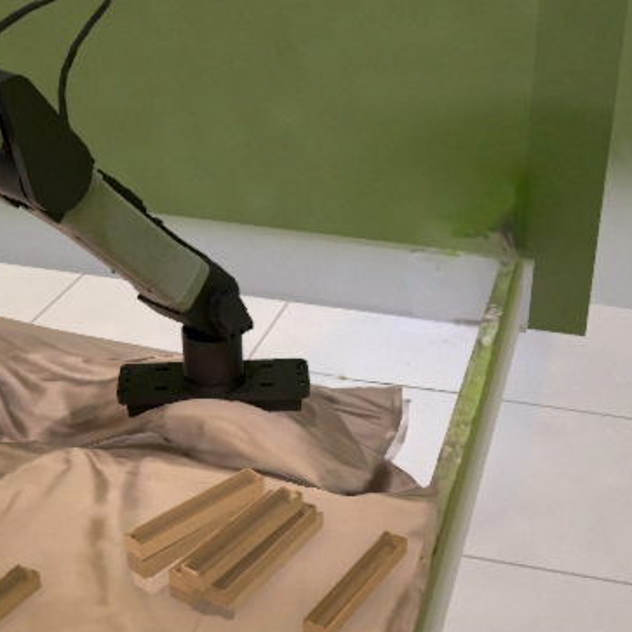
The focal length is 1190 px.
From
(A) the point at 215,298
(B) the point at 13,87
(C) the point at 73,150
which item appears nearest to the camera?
(B) the point at 13,87

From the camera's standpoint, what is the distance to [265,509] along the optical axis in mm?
1019

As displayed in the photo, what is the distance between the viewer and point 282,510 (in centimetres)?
100.2

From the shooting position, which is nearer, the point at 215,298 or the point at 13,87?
the point at 13,87

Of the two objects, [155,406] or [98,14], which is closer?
[98,14]

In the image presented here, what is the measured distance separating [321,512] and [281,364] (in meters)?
0.274

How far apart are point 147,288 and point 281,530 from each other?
268mm

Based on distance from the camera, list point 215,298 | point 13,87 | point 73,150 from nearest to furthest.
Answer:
point 13,87
point 73,150
point 215,298

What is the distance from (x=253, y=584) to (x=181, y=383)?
333 millimetres

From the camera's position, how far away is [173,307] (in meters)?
1.154

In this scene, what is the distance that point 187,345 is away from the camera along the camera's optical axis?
122.9cm

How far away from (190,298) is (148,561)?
11.26 inches

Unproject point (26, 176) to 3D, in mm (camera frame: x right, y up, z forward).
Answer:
(-222, 106, 943)

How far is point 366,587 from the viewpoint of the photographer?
3.161ft

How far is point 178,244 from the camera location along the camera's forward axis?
1134 millimetres

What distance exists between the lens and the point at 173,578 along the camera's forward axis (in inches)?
37.80

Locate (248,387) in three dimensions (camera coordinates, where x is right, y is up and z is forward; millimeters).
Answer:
(-71, -75, 1249)

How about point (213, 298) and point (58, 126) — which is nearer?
point (58, 126)

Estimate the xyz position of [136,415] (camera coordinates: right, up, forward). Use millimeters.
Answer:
(-186, -103, 1249)

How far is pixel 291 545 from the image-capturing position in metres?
1.013

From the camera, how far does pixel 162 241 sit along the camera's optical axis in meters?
1.113

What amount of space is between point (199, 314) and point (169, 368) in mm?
135

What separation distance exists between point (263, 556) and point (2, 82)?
1.365ft
